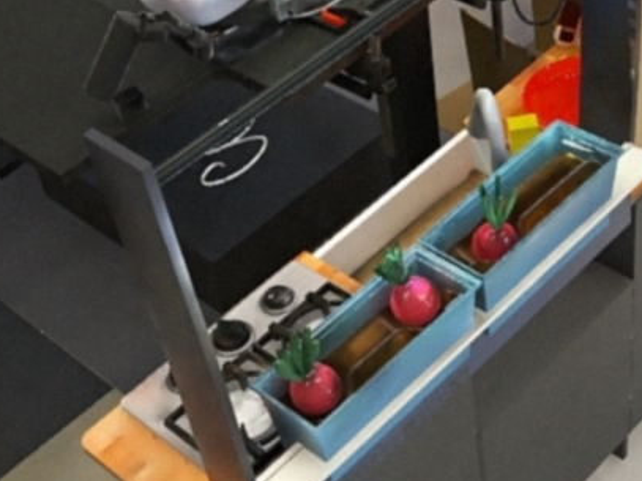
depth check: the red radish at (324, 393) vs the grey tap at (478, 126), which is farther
the grey tap
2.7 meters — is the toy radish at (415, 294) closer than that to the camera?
yes
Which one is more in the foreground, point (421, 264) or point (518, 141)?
point (421, 264)
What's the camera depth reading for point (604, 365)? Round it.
1.9 meters
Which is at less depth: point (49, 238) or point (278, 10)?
point (278, 10)
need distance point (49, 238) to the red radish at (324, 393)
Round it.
1.4 meters
